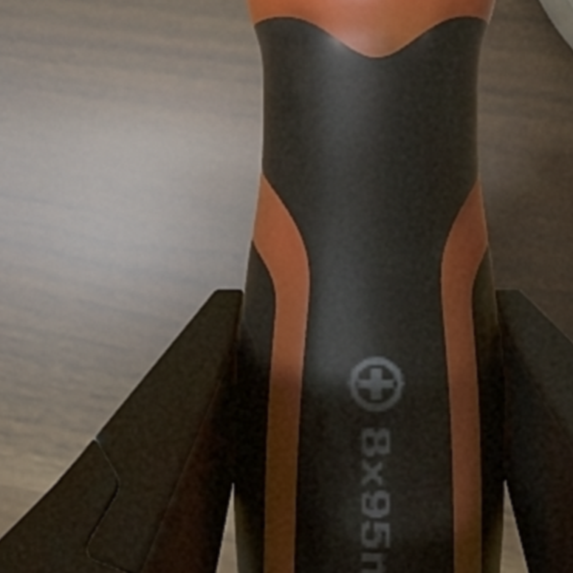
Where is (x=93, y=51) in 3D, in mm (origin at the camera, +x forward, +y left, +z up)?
(201, 48, 59)

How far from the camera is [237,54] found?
0.643 feet

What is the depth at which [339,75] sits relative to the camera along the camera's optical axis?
0.091 m

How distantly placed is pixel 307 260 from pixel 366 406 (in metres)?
0.018

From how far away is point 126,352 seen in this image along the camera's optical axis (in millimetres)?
216

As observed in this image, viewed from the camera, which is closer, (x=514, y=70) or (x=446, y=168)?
(x=446, y=168)

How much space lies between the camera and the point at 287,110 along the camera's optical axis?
9.6 cm

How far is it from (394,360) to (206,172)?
0.397 ft

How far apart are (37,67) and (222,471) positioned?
13.8cm

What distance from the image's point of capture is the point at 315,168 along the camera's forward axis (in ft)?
0.308

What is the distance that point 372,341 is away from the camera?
0.093 metres

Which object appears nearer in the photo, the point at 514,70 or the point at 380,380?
the point at 380,380

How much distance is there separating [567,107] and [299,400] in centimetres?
12.6

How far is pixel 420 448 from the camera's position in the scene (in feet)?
0.309

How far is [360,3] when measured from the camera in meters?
0.088

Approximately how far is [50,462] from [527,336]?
161 millimetres

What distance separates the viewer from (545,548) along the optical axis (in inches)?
3.82

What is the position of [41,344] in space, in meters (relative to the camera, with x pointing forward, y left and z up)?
(0.219, 0.065, -0.015)

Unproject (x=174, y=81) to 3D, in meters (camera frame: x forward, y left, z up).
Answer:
(0.200, 0.028, 0.051)

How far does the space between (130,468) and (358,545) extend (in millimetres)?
29
